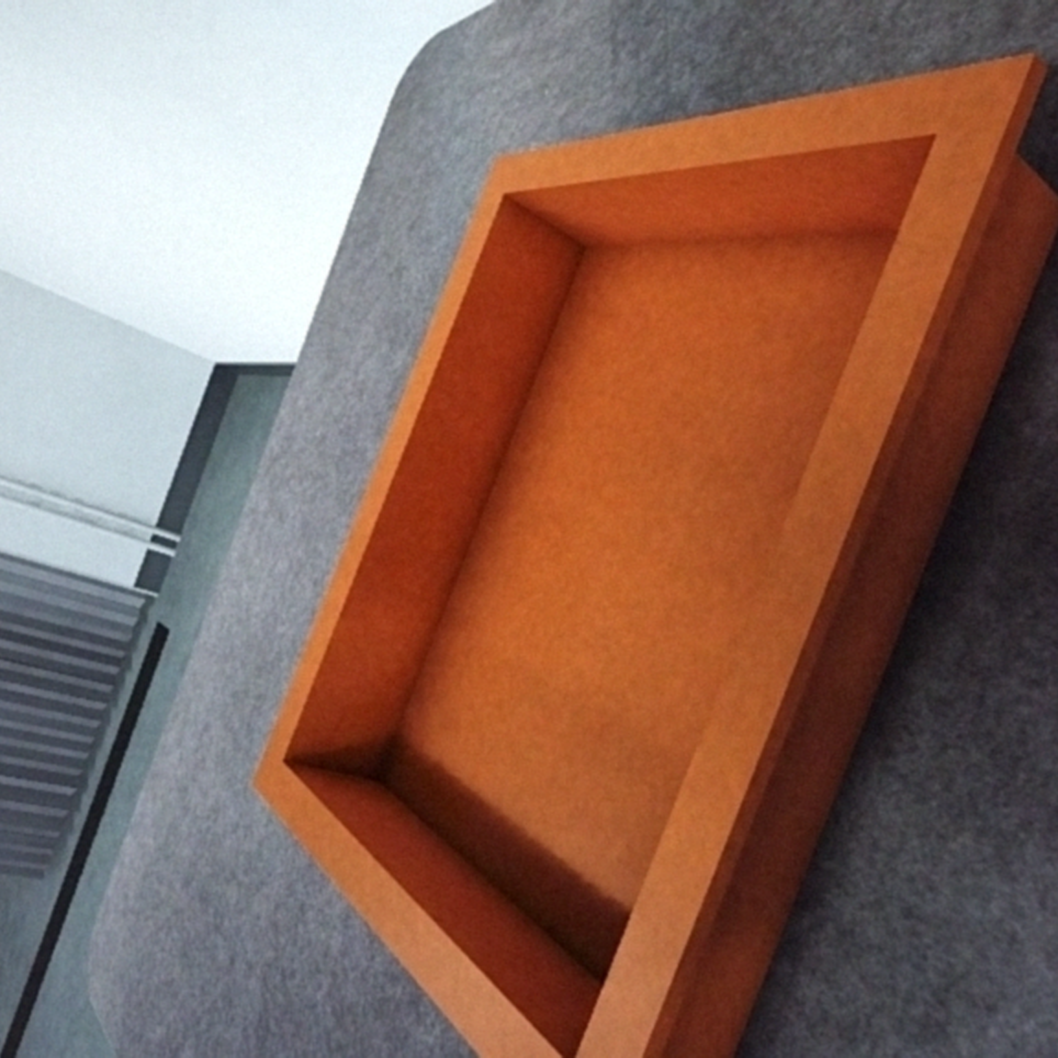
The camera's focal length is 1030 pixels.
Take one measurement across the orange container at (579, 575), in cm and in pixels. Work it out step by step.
True size ≈ 34.5 cm
Edge pixels: (451, 1022), (815, 95)
Apparent size = √((815 - 451)² + (1022 - 95)²) = 996 px
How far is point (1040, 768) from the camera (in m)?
0.290
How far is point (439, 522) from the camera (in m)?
0.528
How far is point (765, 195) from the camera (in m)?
0.397
